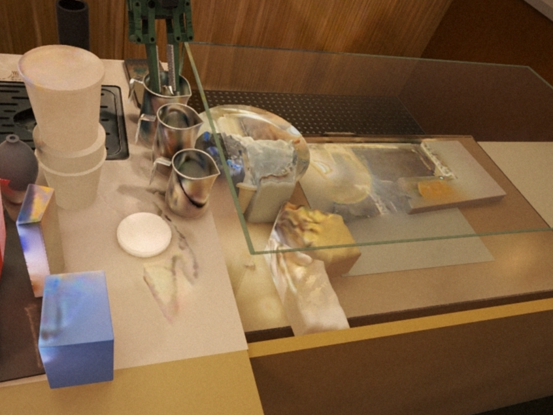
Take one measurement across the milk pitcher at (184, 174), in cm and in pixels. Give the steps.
Real size ≈ 9.4 cm
Opposite edges: (170, 211), (194, 149)
Size in the image = √((194 − 170)² + (211 − 149)²) = 66 px
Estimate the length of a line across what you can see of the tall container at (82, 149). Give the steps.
Real size ≈ 20.8 cm
Opposite edges: (61, 45), (63, 208)
Size in the image = √((63 − 61)² + (208 − 45)²) = 163 px
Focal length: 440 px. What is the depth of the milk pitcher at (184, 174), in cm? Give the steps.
Depth = focal length × real size ÷ size in the image = 440 × 9.4 ÷ 66 = 62.7 cm
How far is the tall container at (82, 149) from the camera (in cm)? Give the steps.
Depth = focal length × real size ÷ size in the image = 440 × 20.8 ÷ 163 = 56.1 cm
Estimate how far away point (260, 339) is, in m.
0.71
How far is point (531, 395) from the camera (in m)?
1.41
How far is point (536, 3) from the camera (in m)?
1.83
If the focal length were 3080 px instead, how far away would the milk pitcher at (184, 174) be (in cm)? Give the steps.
Depth = focal length × real size ÷ size in the image = 3080 × 9.4 ÷ 66 = 438.7 cm
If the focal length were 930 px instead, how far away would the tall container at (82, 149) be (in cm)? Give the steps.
Depth = focal length × real size ÷ size in the image = 930 × 20.8 ÷ 163 = 118.7 cm
